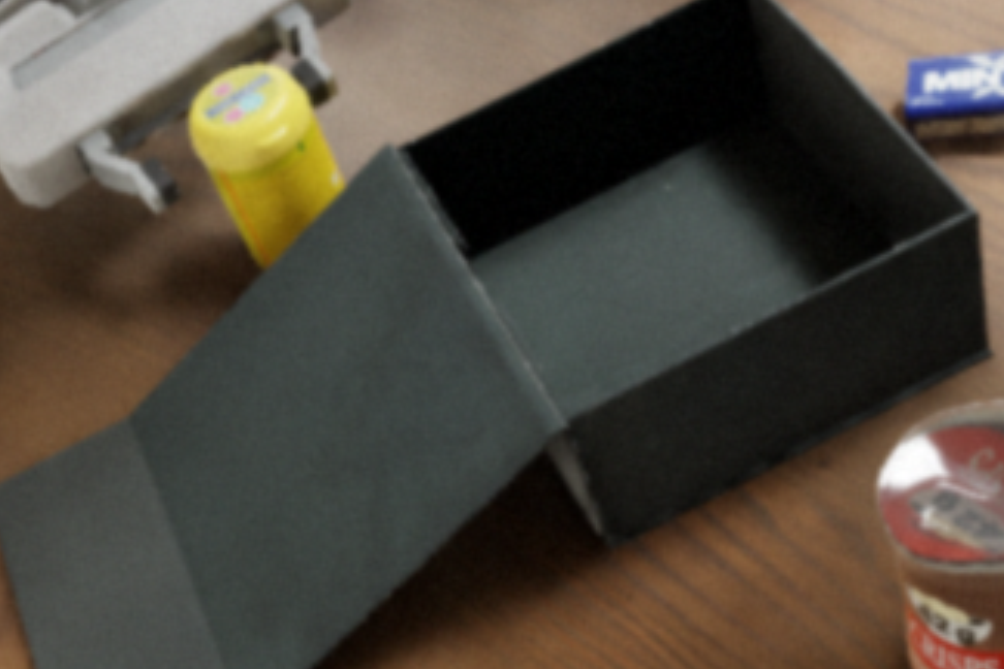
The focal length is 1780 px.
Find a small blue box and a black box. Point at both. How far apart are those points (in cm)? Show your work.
Small blue box: pixel (946, 97), depth ≈ 80.6 cm
Black box: pixel (683, 283), depth ≈ 80.7 cm
Gap across the image ≈ 14.6 cm
Depth gap = 80.7 - 80.6 = 0.1 cm
Straight-line distance = √(gap across the image² + depth gap²) = √(14.6² + 0.1²) = 14.6 cm
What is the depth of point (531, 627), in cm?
72.4
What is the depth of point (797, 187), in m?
0.82
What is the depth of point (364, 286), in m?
0.77
